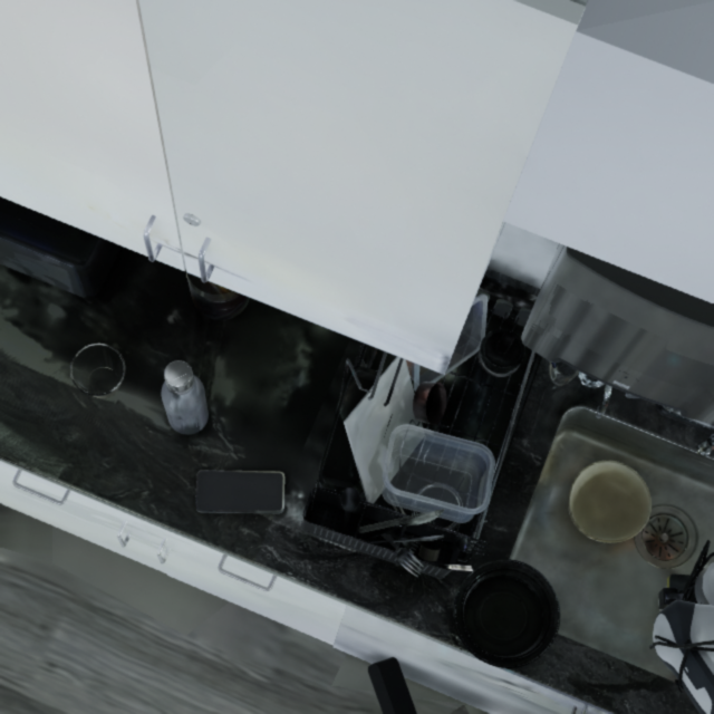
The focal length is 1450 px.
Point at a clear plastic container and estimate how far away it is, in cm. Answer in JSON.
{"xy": [434, 464], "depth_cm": 240.5}
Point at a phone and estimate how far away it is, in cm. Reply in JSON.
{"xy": [260, 494], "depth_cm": 246.6}
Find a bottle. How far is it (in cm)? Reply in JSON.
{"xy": [181, 397], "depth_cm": 231.3}
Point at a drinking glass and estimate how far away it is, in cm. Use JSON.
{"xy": [90, 367], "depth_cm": 251.7}
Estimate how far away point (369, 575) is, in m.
2.448
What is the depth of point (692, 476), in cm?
265.8
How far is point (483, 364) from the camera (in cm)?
249.0
